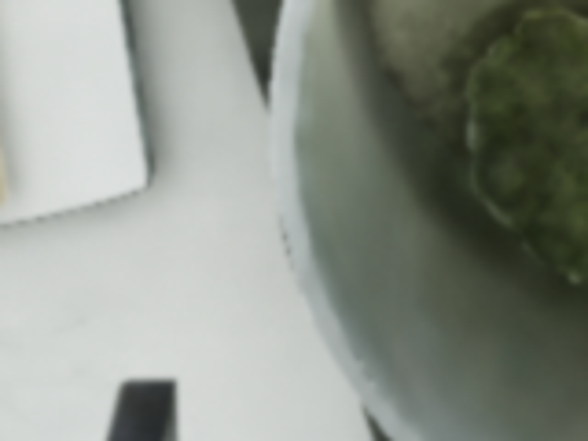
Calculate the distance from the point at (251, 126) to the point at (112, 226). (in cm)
Roughly 5.8 cm.

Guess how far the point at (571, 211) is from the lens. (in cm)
Roughly 27.5 cm.

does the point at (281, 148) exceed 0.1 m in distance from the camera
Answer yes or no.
Yes.

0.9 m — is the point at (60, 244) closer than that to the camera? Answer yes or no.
Yes.

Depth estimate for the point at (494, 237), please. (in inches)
Roughly 12.2 in.

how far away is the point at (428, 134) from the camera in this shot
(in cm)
Roughly 30.5 cm.

